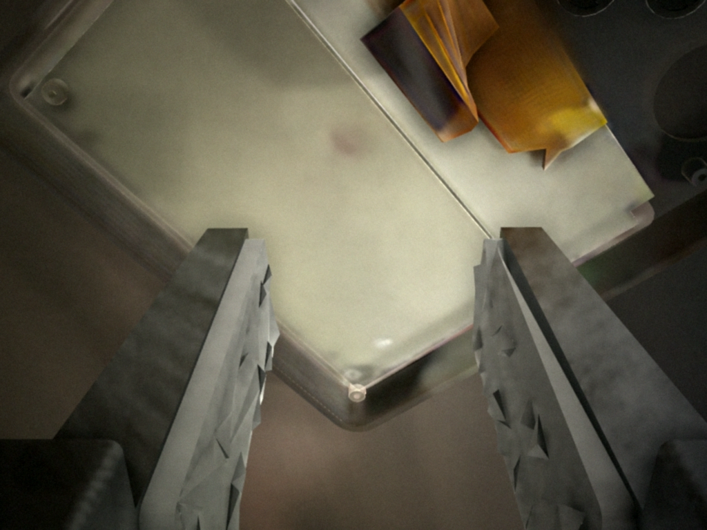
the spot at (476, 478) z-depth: 149 millimeters
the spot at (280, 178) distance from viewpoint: 102 millimeters
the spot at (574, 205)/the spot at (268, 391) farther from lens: the spot at (268, 391)
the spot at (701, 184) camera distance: 99 millimeters
